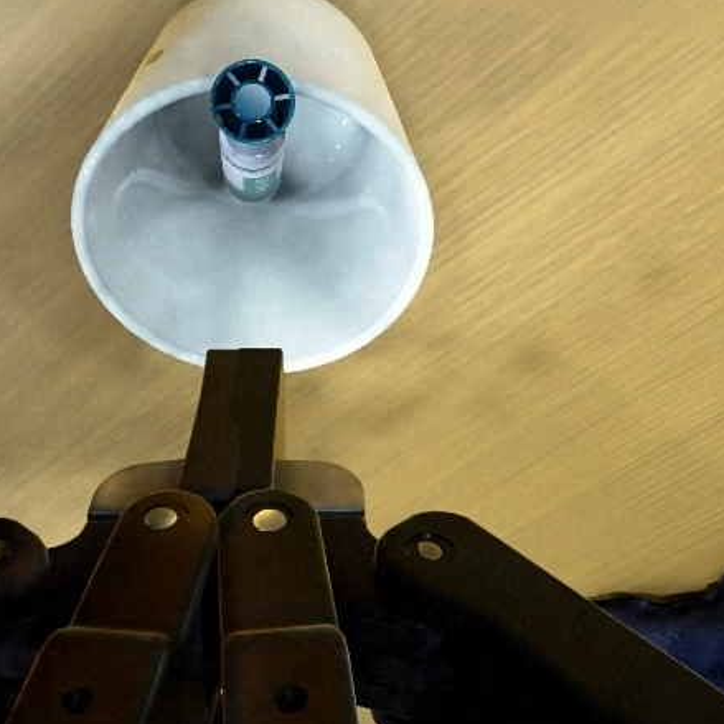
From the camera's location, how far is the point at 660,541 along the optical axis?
1.673 ft

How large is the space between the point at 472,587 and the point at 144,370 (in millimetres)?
329

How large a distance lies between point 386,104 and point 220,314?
0.272ft

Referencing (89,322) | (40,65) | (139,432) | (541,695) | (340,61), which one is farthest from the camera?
(139,432)

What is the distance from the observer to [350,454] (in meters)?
0.47

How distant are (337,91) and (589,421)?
0.793 feet

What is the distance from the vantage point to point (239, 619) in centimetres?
11.2

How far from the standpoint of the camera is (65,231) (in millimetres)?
384

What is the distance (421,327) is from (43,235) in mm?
146

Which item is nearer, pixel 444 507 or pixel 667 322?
pixel 667 322

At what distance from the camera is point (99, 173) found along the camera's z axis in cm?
27.9

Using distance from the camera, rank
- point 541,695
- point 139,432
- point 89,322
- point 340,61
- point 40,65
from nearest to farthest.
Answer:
point 541,695
point 340,61
point 40,65
point 89,322
point 139,432

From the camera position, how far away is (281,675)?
0.329 ft

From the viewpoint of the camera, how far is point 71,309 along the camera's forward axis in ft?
1.34

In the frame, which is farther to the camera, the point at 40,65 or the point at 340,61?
the point at 40,65

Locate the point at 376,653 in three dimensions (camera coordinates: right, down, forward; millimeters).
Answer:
(2, 33, 124)

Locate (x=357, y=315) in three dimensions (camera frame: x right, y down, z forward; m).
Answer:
(-0.001, -0.013, 0.311)

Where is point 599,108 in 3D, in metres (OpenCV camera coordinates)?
(0.080, -0.085, 0.360)

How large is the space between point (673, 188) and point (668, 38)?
0.06m

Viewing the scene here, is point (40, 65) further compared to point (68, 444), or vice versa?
point (68, 444)

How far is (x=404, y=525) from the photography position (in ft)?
0.41

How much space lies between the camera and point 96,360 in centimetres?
42.5

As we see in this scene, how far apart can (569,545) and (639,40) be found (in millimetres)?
251
